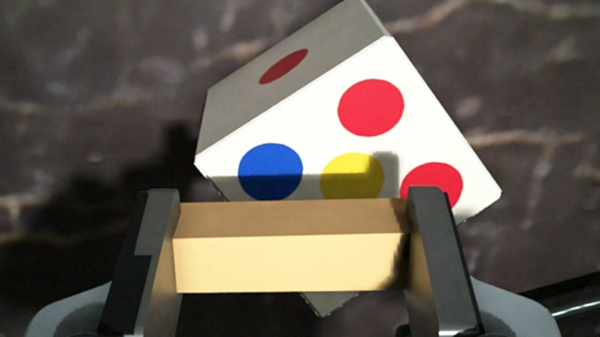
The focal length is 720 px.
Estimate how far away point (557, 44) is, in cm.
22.1
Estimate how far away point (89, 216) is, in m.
0.235
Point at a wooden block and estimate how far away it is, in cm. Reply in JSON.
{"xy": [312, 253], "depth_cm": 13.5}
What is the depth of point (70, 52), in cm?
21.3
